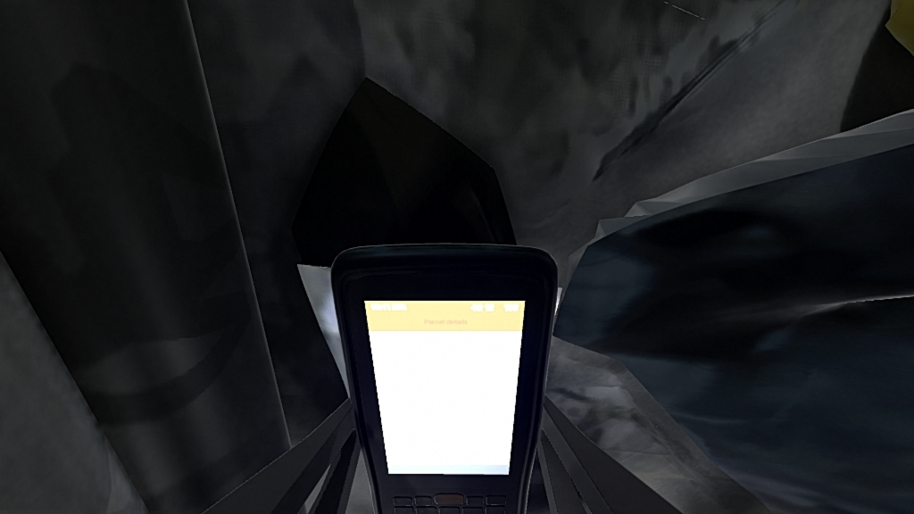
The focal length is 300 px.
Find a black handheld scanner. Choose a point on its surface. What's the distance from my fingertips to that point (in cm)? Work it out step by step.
Where the fingertips would meet: pixel (449, 400), depth ≈ 13.3 cm
Black handheld scanner: pixel (427, 343), depth ≈ 10.4 cm
Ahead = object depth − fingertip depth = 10.4 − 13.3 = -2.9 cm
Right of the fingertips ≈ -0.7 cm
Down from the fingertips ≈ -3.3 cm
Straight-line distance = √(ahead² + right² + down²) = √((-2.9)² + (-0.7)² + (-3.3)²) = 4.4 cm
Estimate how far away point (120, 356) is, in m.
0.100
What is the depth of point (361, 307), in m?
0.099
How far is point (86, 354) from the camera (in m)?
0.096
